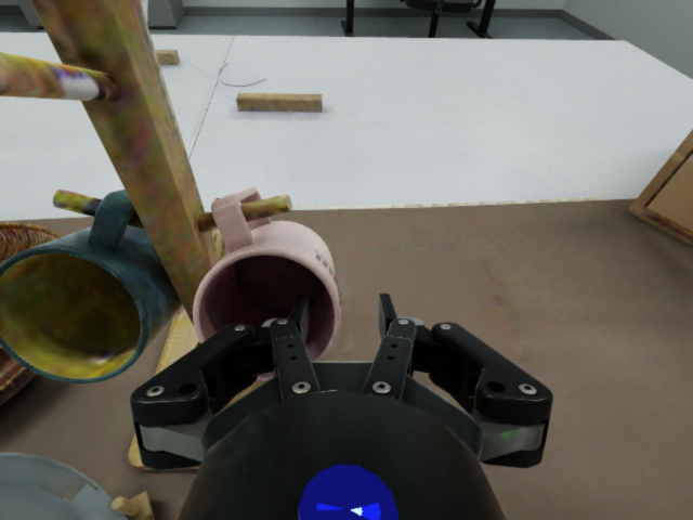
farther from camera: the wooden plate rack at (132,509) than the wooden bar at (297,105)?

no

Estimate depth: the spot at (472,358).

13.8 centimeters

Who is nearer to the camera, the spot at (590,314) or the spot at (614,197)?

the spot at (590,314)

Give me the range from the camera to the spot at (23,228).

45.4 centimeters

Guess how far the spot at (679,517) is from the lens.

30.8 centimeters

